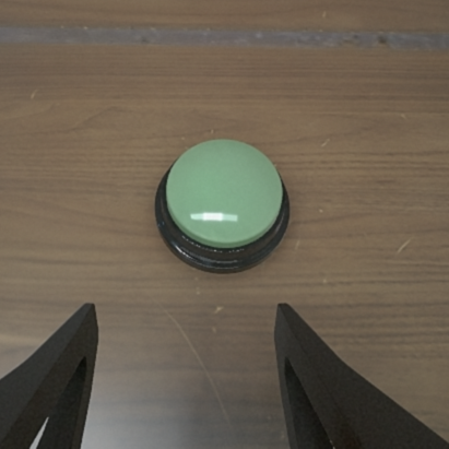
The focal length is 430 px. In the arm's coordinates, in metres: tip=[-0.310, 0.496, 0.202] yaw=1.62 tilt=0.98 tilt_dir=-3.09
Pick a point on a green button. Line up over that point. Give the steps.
Green button: pixel (238, 217)
Spot straight below the gripper: (189, 360)
Error right in the picture ≈ 0.028 m
Error up in the picture ≈ 0.073 m
Picture right, in the arm's axes = (cos(yaw), sin(yaw)) = (cos(1.62), sin(1.62)) = (-0.049, 0.999)
Picture up, in the arm's axes = (-sin(yaw), cos(yaw)) = (-0.999, -0.049)
Move = error right · picture right + error up · picture up = 0.028 · (-0.049, 0.999) + 0.073 · (-0.999, -0.049) = (-0.074, 0.024) m
Goal = tip + move = (-0.310, 0.496) + (-0.074, 0.024) = (-0.384, 0.520) m
Distance to move = √((-0.074)² + 0.024²) = 0.078 m
Lined up before the move (within 0.02 m)? 0.078 ≥ 0.02, so no
